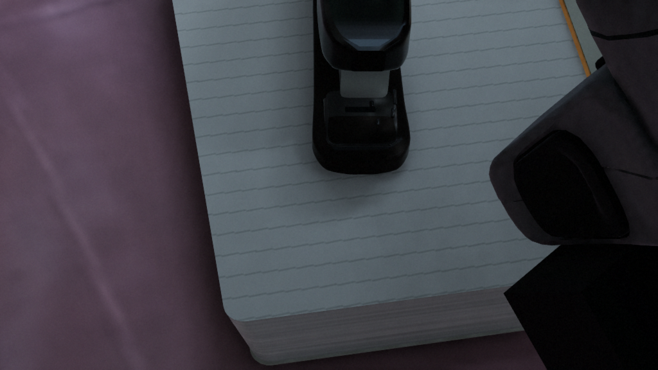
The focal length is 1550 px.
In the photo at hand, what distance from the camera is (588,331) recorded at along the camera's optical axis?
299mm

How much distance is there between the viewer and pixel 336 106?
50.2cm

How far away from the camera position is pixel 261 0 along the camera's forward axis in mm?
542

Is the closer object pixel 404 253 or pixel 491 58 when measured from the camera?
pixel 404 253

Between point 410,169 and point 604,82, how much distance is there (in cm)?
23.2

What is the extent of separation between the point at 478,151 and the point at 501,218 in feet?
0.090

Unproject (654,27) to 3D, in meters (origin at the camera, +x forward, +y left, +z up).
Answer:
(0.239, -0.050, 0.024)

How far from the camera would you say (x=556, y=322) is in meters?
0.306

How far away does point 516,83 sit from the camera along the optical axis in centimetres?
52.2

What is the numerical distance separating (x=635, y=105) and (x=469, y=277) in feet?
0.707

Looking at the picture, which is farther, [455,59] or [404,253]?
[455,59]

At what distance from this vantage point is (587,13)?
0.844ft

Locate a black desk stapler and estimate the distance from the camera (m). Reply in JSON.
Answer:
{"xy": [347, 123], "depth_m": 0.497}

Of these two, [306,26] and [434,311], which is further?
[306,26]

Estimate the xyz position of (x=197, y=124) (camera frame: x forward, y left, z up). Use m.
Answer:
(0.506, 0.043, 0.020)

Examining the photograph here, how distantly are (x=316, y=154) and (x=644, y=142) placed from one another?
9.43 inches

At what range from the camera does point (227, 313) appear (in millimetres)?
461

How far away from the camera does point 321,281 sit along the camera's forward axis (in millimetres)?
469
